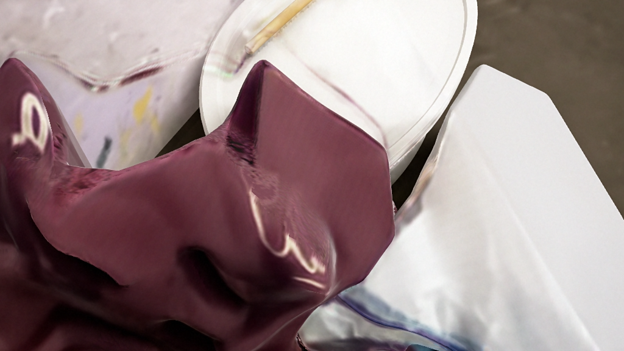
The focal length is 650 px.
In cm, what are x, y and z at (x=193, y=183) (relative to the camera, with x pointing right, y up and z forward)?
(-4.9, -0.3, 27.0)

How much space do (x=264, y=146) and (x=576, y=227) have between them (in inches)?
6.70

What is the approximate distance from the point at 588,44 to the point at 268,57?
25.8 cm

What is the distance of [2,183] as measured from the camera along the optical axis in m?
0.26

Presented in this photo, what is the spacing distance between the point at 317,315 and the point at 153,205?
0.10 meters

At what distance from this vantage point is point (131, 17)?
0.36 metres

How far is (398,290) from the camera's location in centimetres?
30.5

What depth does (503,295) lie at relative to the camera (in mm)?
301

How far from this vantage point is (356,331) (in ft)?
1.02

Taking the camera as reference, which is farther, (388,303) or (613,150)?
(613,150)

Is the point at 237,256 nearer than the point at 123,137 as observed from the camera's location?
Yes

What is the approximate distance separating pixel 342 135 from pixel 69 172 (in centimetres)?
13.7

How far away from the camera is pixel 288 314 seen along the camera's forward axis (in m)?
0.30

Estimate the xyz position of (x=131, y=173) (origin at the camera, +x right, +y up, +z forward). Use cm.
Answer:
(-7.1, 0.1, 25.9)

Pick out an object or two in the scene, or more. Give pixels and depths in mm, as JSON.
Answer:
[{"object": "wooden stick", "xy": [284, 19], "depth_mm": 416}]

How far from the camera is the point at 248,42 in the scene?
404 mm

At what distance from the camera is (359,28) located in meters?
0.42
